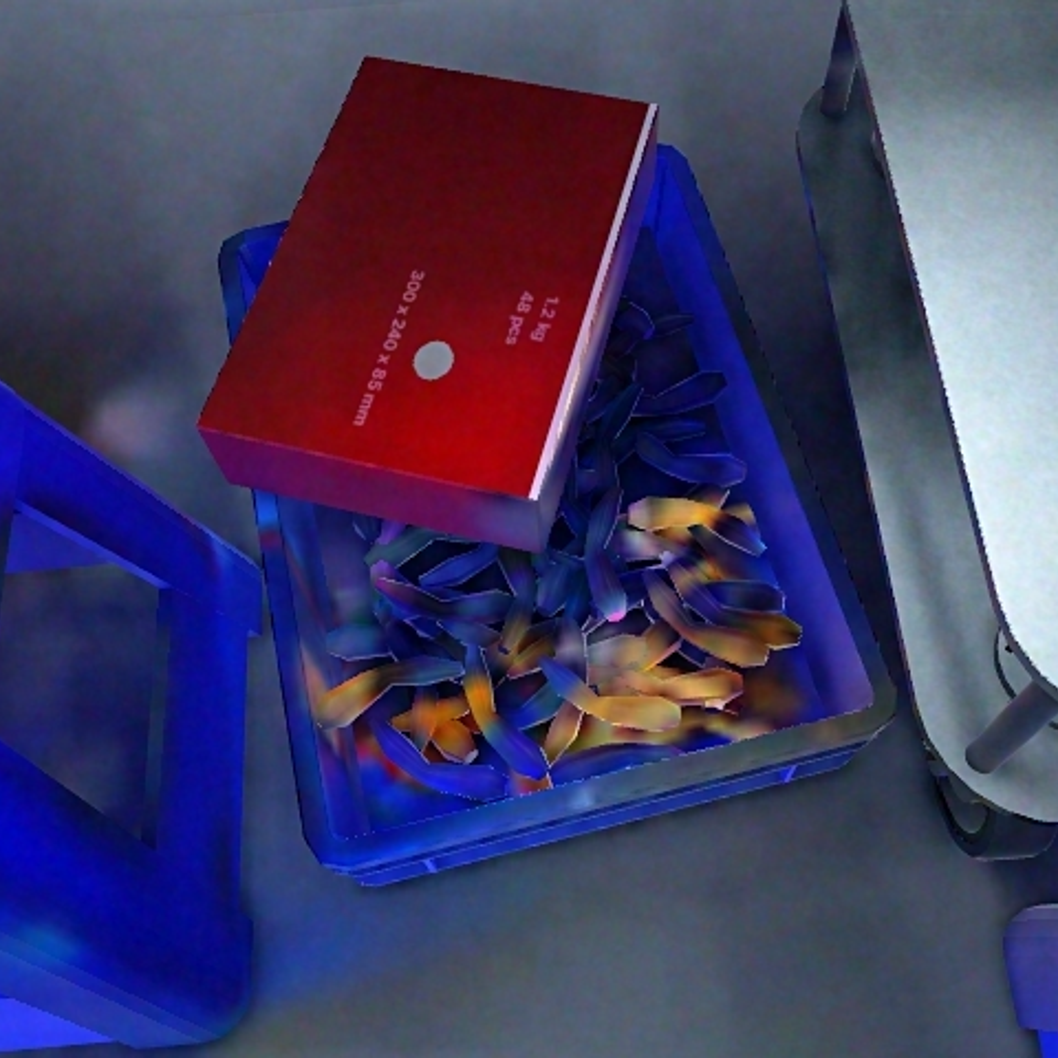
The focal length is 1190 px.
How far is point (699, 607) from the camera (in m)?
0.89
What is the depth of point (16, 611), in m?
1.03
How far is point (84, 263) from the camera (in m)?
1.20
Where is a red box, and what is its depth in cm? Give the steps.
Position in the image: (413, 201)
Edge pixels: (278, 245), (605, 342)
Apparent span = √((605 - 278)² + (342 - 245)²) = 341 px
Actual span ≈ 26.3 cm
Depth = focal length · actual span / apparent span = 1190 · 26.3 / 341 = 91.8 cm
